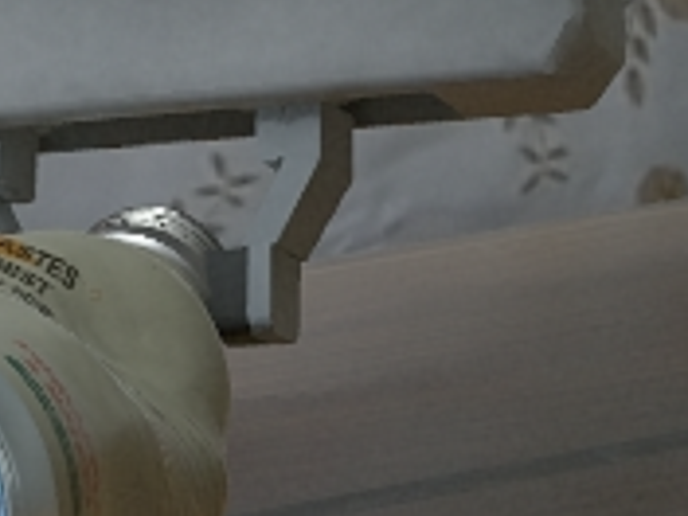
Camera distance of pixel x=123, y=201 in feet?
4.3 feet
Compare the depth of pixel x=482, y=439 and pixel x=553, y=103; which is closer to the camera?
pixel x=553, y=103
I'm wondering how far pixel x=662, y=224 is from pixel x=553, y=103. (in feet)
1.3 feet
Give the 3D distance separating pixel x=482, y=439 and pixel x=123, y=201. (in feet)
0.8 feet
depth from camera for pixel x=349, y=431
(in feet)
3.7 feet
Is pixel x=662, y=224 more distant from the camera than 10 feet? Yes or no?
no
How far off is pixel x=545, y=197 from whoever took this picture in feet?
4.5 feet
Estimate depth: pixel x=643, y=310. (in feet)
4.0 feet
